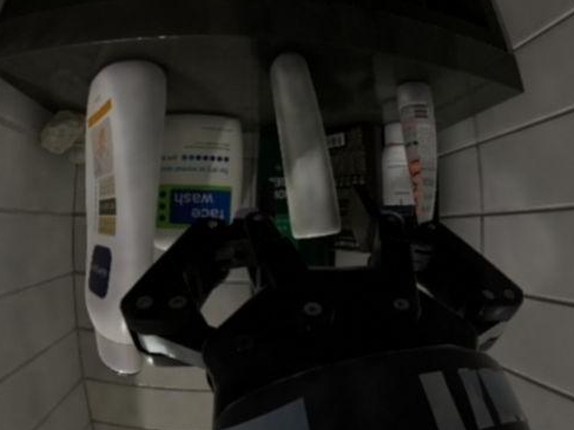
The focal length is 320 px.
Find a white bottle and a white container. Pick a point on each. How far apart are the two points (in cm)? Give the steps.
White bottle: at (121, 232), depth ≈ 18.2 cm
White container: at (294, 97), depth ≈ 18.0 cm
Gap in the image plane ≈ 13.3 cm
Depth gap = 18.2 - 18.0 = 0.2 cm
Straight-line distance = √(gap in the image plane² + depth gap²) = √(13.3² + 0.2²) = 13.3 cm
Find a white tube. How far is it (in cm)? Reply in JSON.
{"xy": [422, 120], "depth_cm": 21.1}
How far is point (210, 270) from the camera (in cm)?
13.4
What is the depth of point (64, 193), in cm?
32.6
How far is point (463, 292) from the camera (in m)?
0.111
